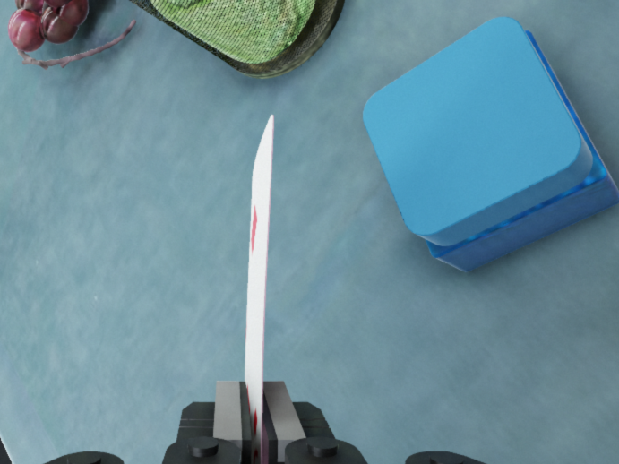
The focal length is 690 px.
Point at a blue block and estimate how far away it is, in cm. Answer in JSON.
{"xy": [480, 104], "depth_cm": 23.4}
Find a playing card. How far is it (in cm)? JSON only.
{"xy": [258, 304], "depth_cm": 14.1}
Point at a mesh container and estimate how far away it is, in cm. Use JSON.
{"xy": [271, 68], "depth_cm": 36.1}
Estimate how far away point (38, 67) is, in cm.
48.9
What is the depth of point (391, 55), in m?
0.32
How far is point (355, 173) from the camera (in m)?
0.33
